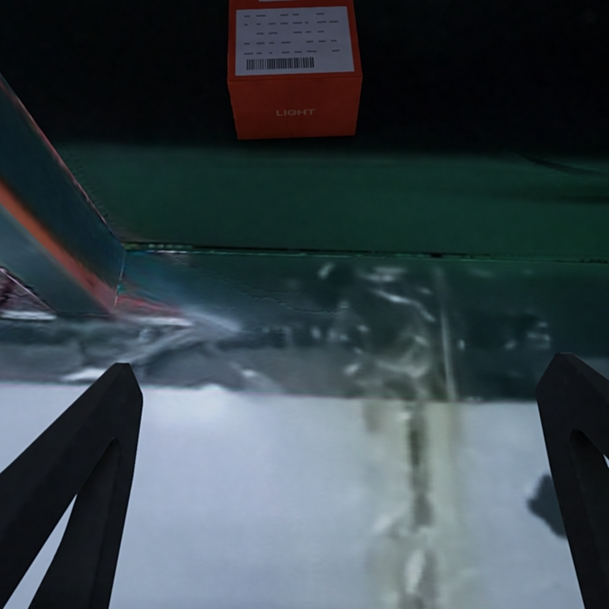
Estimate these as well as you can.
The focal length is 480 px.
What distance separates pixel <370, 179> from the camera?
36 cm

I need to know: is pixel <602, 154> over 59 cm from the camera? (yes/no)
no

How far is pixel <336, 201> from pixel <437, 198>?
8 cm

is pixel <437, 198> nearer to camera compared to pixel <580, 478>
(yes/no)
no

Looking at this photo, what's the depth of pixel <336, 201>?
36 cm

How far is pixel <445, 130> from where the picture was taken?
38 cm

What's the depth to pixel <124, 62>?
41 cm

